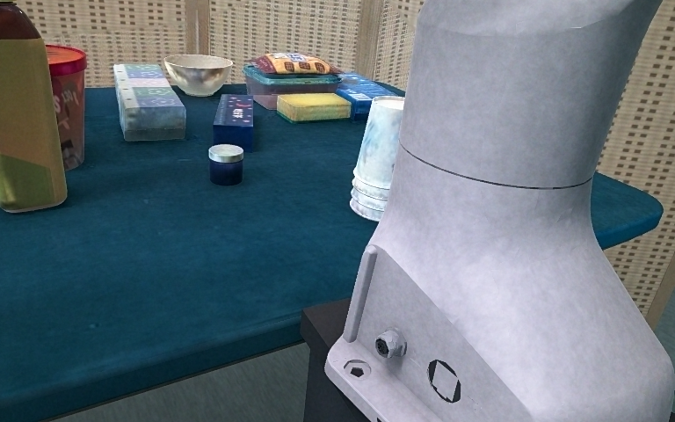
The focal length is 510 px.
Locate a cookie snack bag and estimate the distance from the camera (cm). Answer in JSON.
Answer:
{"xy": [311, 62], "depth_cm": 89.9}

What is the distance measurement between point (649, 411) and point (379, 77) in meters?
1.20

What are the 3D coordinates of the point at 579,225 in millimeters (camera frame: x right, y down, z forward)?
(128, 8, 272)

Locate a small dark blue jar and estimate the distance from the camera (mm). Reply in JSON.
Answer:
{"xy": [229, 173], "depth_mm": 581}

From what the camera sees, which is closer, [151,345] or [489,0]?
[489,0]

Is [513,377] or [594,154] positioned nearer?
[513,377]

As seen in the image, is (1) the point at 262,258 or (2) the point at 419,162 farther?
(1) the point at 262,258

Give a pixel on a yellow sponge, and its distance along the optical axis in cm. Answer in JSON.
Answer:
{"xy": [301, 112], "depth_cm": 82.2}

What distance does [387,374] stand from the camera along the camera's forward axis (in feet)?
1.01

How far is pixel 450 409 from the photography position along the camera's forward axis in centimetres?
27.2

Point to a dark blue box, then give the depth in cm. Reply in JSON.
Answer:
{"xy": [234, 112], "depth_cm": 72.2}

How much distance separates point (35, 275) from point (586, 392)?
39.0 centimetres

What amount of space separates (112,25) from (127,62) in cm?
10.0

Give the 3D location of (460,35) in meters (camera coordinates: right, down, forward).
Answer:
(0.056, -0.080, 0.236)

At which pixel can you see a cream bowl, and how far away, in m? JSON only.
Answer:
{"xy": [204, 71], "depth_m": 0.872}

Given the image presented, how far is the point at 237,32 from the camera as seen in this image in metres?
1.43

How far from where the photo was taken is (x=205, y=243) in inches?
18.52

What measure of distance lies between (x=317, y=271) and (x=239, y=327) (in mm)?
98

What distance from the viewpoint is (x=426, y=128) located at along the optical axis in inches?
10.38

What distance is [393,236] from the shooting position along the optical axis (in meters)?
0.29

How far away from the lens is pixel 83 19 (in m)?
1.35

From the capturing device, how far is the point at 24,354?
328 millimetres
